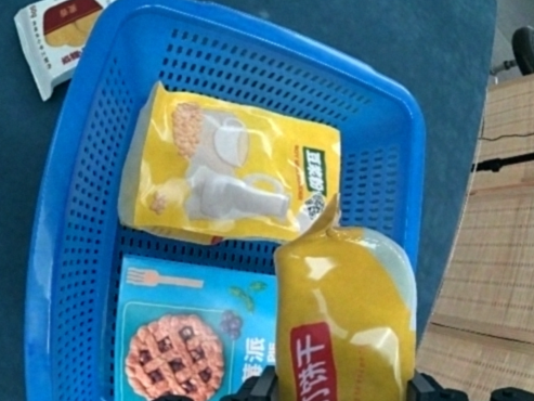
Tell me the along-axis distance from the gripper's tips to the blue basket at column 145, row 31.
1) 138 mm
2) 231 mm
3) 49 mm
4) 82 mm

3)

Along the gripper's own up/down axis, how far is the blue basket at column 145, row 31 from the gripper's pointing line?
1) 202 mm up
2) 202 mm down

1)

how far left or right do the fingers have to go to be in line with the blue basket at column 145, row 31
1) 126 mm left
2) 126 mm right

1)

